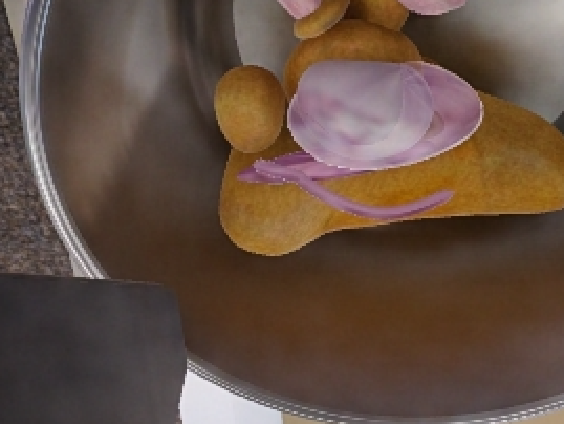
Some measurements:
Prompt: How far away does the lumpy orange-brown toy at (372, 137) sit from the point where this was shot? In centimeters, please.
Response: It's 13.9 centimeters away.

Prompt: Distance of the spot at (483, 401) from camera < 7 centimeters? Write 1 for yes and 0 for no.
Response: 0

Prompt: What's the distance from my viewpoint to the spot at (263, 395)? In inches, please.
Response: Roughly 6.6 inches from the viewpoint.

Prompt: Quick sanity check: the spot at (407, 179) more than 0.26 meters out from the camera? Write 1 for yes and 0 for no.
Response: 0

